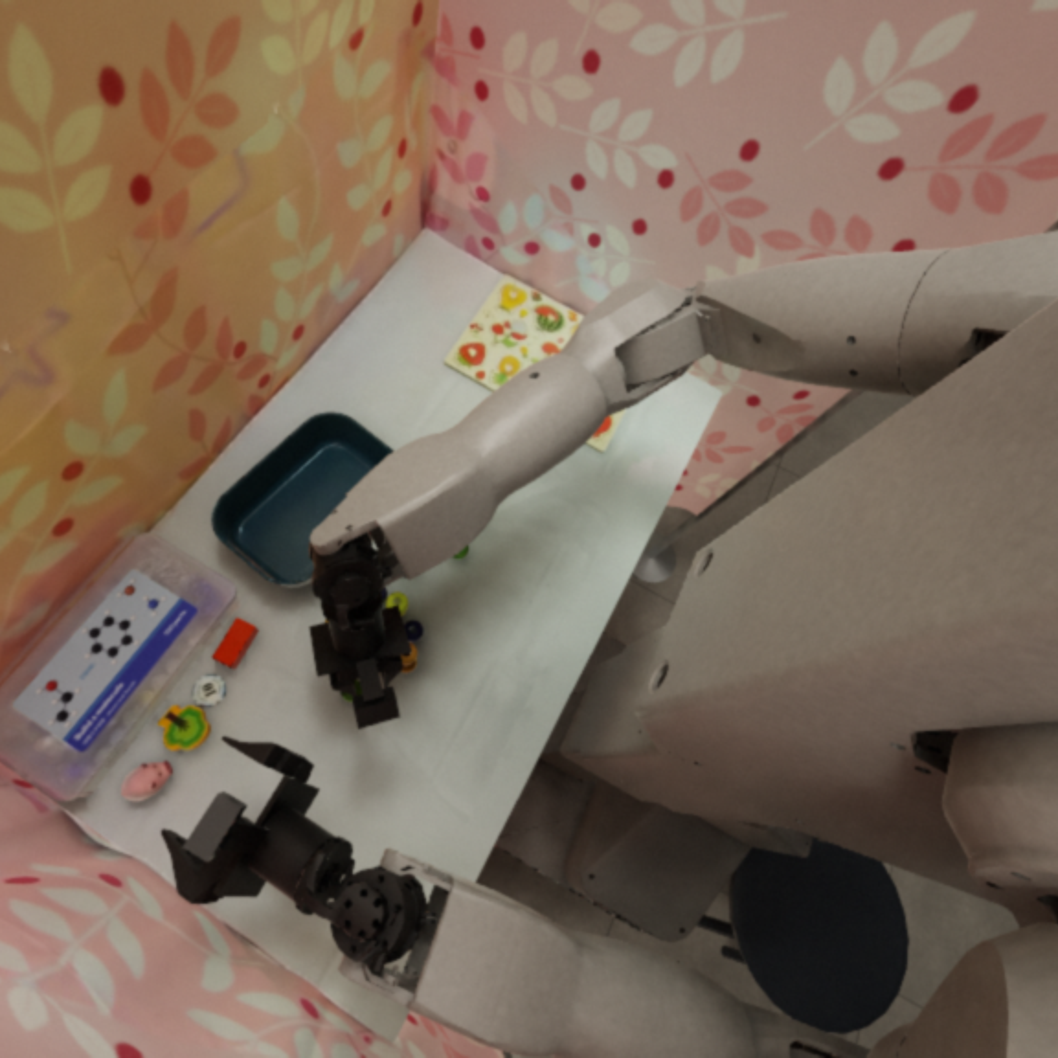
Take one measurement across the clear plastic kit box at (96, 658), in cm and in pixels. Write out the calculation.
Physical span ≈ 15.3 cm
Opposite edges: (55, 626), (159, 707)
Apparent span = √((159 − 55)² + (707 − 626)²) = 132 px
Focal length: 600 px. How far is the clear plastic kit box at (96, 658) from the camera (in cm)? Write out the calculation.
Depth = focal length × physical span / apparent span = 600 × 15.3 / 132 = 69.5 cm
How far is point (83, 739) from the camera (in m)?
0.668
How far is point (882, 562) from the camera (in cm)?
30.1
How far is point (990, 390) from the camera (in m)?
0.291
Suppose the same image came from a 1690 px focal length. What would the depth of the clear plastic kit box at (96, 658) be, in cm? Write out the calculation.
Depth = focal length × physical span / apparent span = 1690 × 15.3 / 132 = 195.9 cm
